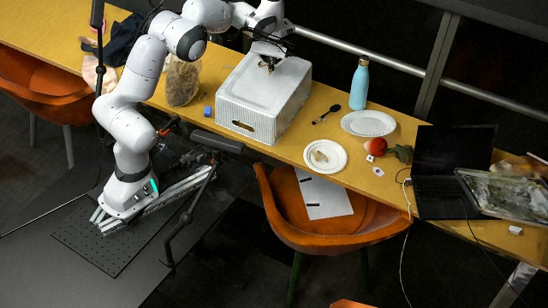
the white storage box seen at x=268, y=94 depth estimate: 2.4 m
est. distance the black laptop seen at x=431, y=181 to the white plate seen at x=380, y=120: 0.4 m
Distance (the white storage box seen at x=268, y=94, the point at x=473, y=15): 0.8 m
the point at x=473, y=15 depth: 2.1 m
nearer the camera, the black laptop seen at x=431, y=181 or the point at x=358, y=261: The black laptop seen at x=431, y=181
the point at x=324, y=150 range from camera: 2.4 m
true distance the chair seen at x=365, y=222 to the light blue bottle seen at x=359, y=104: 0.5 m
